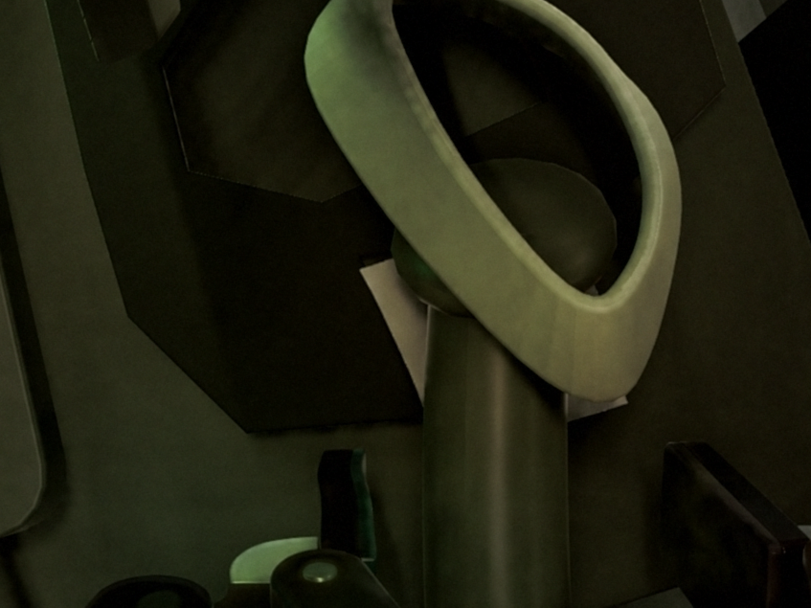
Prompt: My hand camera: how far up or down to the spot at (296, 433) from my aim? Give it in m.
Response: up 0.003 meters

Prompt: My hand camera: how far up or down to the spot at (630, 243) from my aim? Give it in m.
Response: up 0.037 meters

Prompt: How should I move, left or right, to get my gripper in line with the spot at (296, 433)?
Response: left

